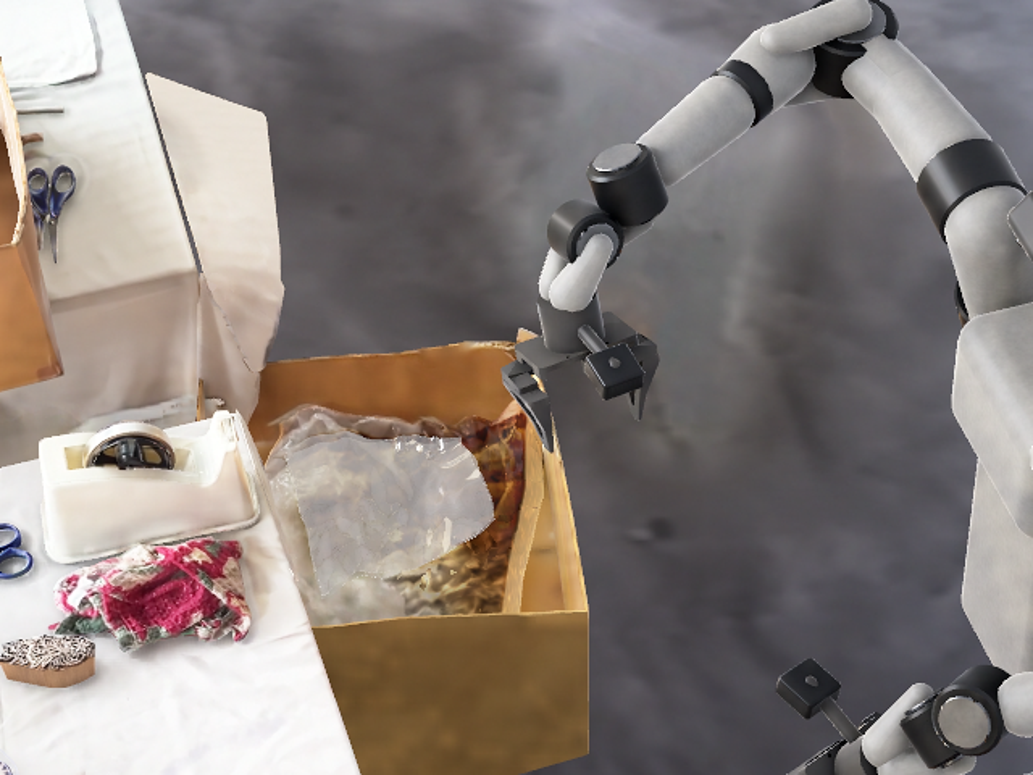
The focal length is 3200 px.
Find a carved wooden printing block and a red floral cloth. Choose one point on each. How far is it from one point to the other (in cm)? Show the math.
Carved wooden printing block: pixel (73, 656), depth ≈ 309.6 cm
Red floral cloth: pixel (160, 607), depth ≈ 314.2 cm
Gap in the image plane ≈ 9.0 cm
Depth gap = 314.2 - 309.6 = 4.6 cm
Straight-line distance = sqrt(gap in the image plane^2 + depth gap^2) = sqrt(9.0^2 + 4.6^2) = 10.1 cm
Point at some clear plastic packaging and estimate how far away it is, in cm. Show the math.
Pixel: (362, 498)
Edges: (303, 522), (477, 465)
Span in pixels = sqrt((477 - 303)^2 + (522 - 465)^2) = 183 px
True span ≈ 21.3 cm
Depth = focal length * true span / span in pixels = 3200 * 21.3 / 183 = 372.5 cm
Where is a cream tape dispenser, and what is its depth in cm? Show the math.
Pixel: (167, 481)
Edges: (41, 503), (243, 461)
Span in pixels = sqrt((243 - 41)^2 + (503 - 461)^2) = 206 px
True span ≈ 20.4 cm
Depth = focal length * true span / span in pixels = 3200 * 20.4 / 206 = 316.9 cm
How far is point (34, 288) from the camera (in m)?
3.301
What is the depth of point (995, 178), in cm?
288.8
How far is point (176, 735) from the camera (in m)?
3.064
